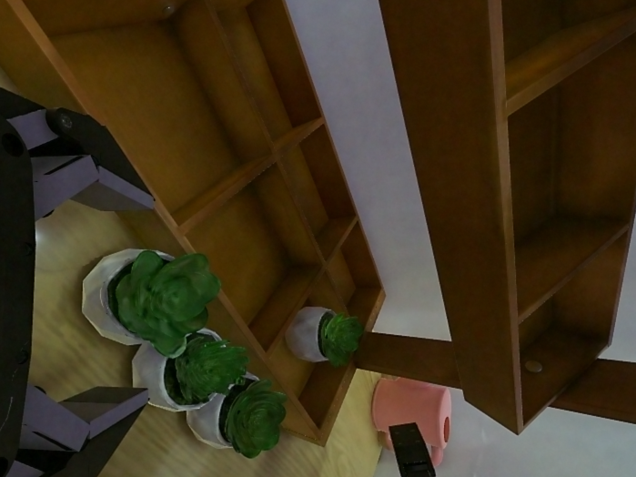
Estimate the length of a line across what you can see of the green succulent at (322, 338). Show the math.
Actual size ≈ 6.1 cm
Edges: (317, 361), (329, 309)
Size in pixels = √((329 - 317)² + (361 - 309)²) = 53 px
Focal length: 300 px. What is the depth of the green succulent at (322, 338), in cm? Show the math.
Distance = focal length · actual size / size in pixels = 300 · 6.1 / 53 = 34.5 cm
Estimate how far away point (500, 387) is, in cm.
23.8
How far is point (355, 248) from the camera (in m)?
0.453
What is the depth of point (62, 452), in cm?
10.2
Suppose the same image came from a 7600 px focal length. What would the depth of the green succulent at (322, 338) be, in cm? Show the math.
Distance = focal length · actual size / size in pixels = 7600 · 6.1 / 53 = 874.7 cm
